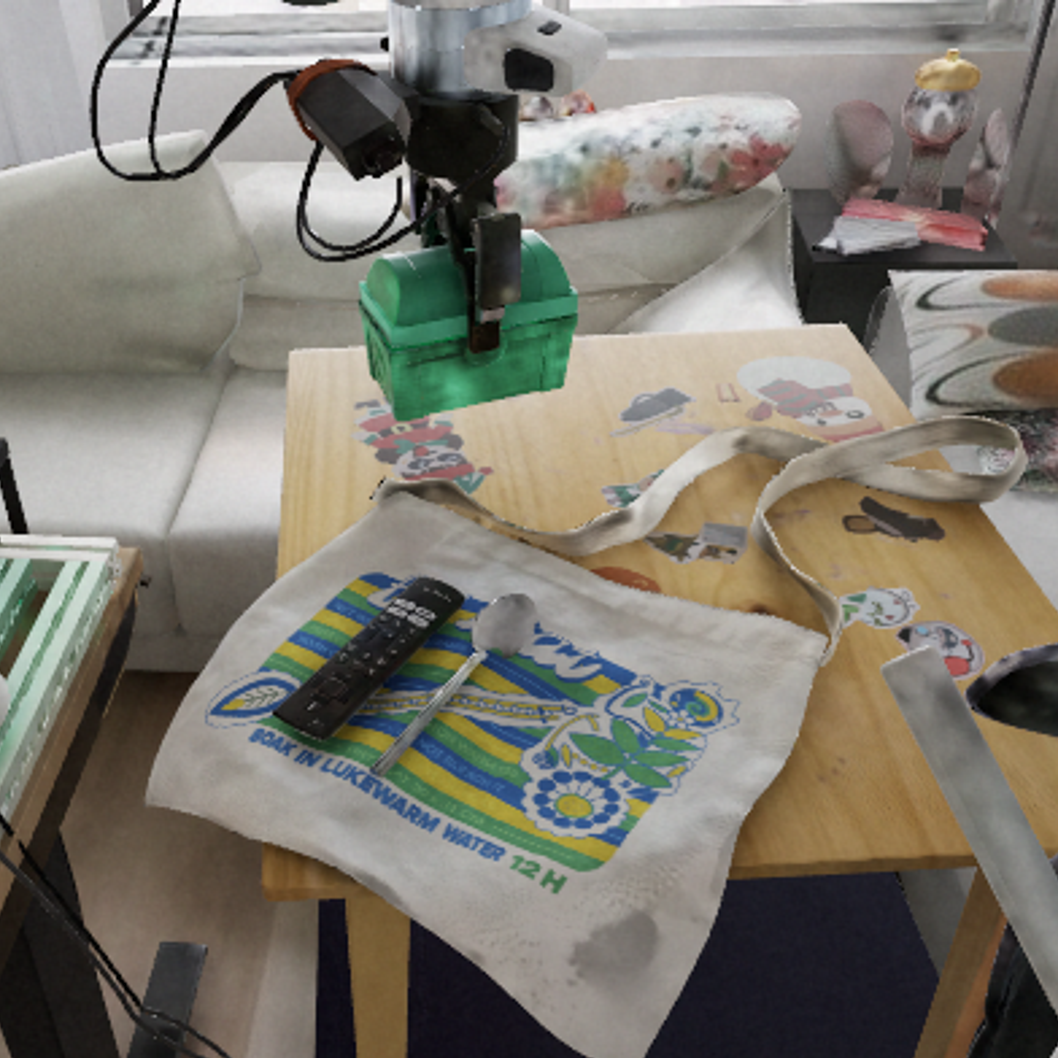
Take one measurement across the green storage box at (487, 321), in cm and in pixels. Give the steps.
True size ≈ 15.3 cm
Endpoints: (364, 343), (577, 306)
Size in pixels = √((577 - 364)² + (343 - 306)²) = 216 px
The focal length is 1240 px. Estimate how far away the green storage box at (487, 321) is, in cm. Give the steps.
Distance from the camera = focal length · true size / size in pixels = 1240 · 15.3 / 216 = 87.8 cm
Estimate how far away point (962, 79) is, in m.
2.206
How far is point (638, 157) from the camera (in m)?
2.161
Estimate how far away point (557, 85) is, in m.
0.719
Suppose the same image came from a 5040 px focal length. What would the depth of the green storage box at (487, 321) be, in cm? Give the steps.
Distance from the camera = focal length · true size / size in pixels = 5040 · 15.3 / 216 = 357.0 cm
